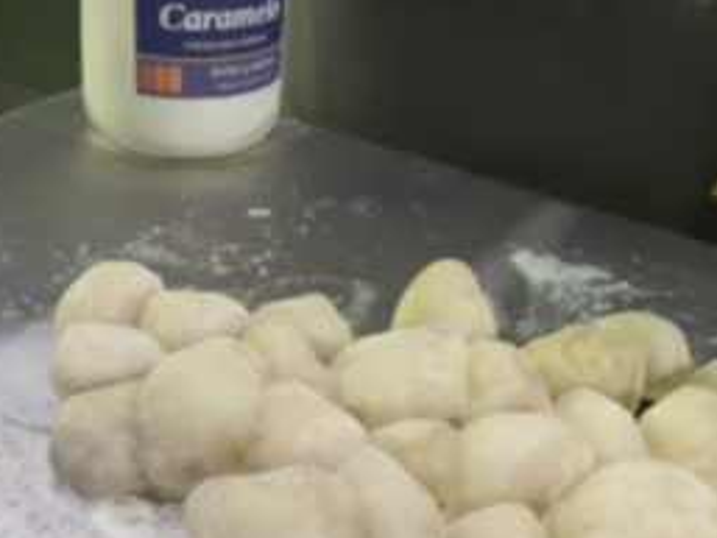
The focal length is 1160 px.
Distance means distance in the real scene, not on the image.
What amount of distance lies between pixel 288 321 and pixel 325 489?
16.1 cm

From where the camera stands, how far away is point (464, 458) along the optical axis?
1.763 feet

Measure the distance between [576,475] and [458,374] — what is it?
8.7 centimetres

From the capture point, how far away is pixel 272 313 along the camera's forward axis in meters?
0.636

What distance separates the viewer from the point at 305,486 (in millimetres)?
484

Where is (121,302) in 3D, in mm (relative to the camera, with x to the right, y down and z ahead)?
(-132, 19, 640)

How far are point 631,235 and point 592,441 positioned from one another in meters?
0.321

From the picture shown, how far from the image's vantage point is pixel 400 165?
93.6 cm

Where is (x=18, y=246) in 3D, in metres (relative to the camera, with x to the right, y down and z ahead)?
(-0.226, -0.015, 0.764)

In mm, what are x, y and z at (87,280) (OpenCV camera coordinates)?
(-152, 6, 647)

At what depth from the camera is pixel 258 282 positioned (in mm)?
747

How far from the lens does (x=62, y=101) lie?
1.003 meters

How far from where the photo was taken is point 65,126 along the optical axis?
954mm

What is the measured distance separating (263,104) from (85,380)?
39.4 centimetres

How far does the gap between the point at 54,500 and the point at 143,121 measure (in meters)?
0.406

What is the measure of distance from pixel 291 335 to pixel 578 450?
16.2 cm

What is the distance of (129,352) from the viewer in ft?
1.910

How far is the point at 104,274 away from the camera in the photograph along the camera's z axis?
0.649 m
